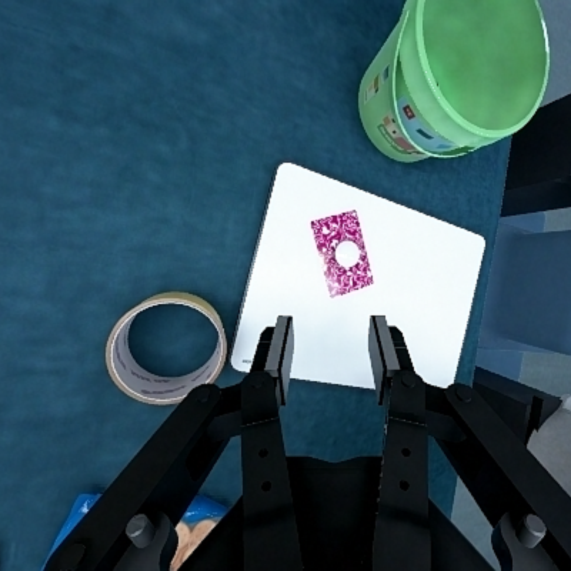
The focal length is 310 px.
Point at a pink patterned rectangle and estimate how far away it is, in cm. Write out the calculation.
Location: (360, 273)
Endpoints: (332, 215), (352, 291)
Size in pixels = sqrt((352 - 332)^2 + (291 - 215)^2) = 79 px
Physical size: about 8.5 cm
Distance from the camera = focal length * physical size / size in pixels = 310 * 8.5 / 79 = 33.4 cm
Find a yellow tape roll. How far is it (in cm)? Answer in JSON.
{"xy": [146, 386], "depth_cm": 26.2}
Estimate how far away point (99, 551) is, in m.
0.07
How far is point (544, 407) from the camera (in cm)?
47.8
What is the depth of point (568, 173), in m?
0.49
